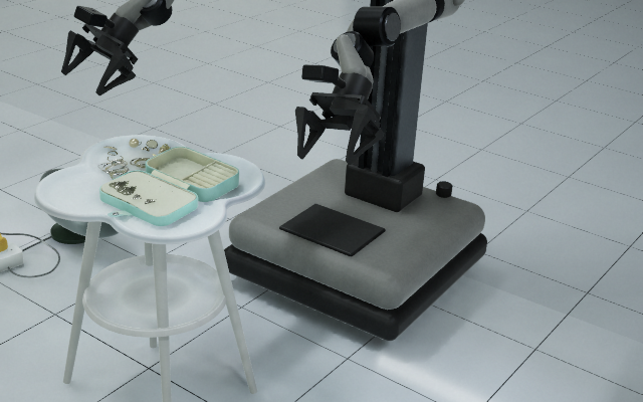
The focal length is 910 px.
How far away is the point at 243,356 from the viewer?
5.943 feet

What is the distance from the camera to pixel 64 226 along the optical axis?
227.7 cm

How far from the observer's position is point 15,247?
88.33 inches

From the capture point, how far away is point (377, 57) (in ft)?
6.784

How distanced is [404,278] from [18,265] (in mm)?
972

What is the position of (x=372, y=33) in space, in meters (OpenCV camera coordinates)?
(0.082, -0.270, 1.462)

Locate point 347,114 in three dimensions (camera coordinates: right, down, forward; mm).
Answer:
(40, -135, 1404)

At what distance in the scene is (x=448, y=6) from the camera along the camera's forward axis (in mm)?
1605

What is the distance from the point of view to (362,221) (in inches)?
83.50

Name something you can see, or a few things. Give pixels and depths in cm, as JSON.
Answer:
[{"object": "open jewelry box", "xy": [208, 180], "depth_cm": 162.9}, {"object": "white power strip", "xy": [11, 257], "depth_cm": 221.3}]

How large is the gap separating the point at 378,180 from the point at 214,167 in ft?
1.979

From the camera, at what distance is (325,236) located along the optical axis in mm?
2050

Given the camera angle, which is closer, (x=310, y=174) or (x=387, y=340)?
(x=387, y=340)

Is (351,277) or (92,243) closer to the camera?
(92,243)

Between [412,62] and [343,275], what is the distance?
51.2cm

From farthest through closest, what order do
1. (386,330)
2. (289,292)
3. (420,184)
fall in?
(420,184) → (289,292) → (386,330)

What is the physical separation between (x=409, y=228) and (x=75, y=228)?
825mm

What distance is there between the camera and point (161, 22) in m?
1.713
